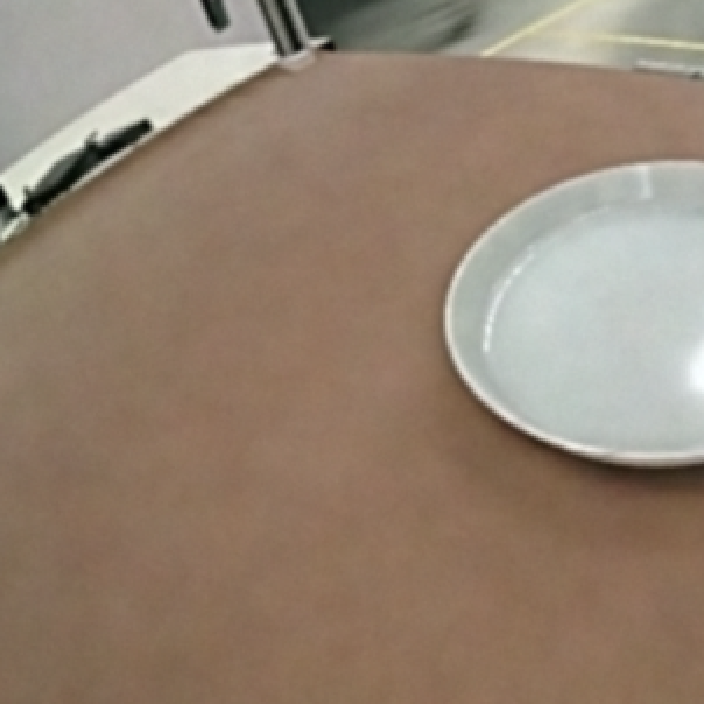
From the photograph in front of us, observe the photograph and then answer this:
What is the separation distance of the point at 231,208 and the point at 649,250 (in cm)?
34.5

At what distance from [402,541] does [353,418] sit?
0.070 metres

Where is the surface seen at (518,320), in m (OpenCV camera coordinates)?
(0.075, -0.014, 0.269)

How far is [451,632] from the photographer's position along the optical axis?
0.184m

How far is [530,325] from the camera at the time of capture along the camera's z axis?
26.4cm

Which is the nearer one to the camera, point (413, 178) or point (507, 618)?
point (507, 618)

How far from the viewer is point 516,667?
16.6 cm

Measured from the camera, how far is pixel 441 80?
54.9 centimetres

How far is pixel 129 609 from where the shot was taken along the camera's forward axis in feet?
0.799

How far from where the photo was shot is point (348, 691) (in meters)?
0.183

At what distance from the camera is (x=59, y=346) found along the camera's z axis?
0.453 m

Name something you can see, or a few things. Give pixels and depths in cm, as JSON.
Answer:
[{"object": "plate", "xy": [639, 280], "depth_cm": 25.4}]

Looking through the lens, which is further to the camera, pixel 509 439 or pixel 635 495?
pixel 509 439

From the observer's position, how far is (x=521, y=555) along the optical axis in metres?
0.193

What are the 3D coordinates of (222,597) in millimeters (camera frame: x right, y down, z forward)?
(-54, 96, 230)

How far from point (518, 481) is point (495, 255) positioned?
123mm

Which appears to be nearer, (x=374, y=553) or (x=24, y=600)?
(x=374, y=553)

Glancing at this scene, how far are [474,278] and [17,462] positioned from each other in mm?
308
